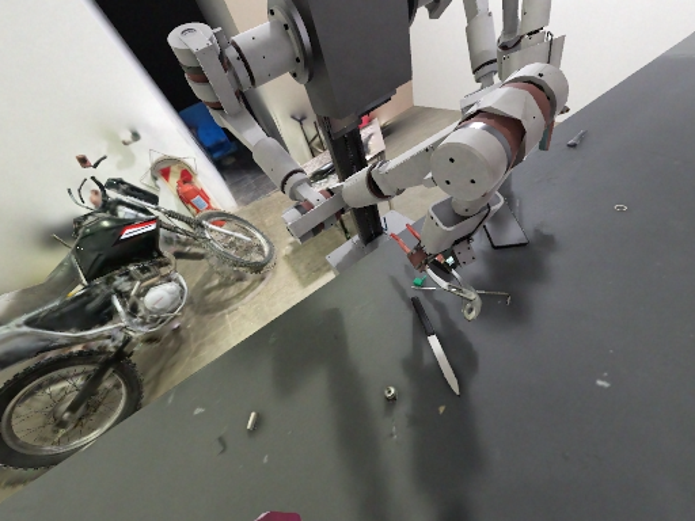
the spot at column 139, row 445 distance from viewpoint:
48.2 cm
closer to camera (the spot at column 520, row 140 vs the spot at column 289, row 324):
the spot at column 520, row 140
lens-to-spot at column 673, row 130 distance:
62.1 cm
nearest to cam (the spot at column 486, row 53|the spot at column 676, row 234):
the spot at column 676, row 234
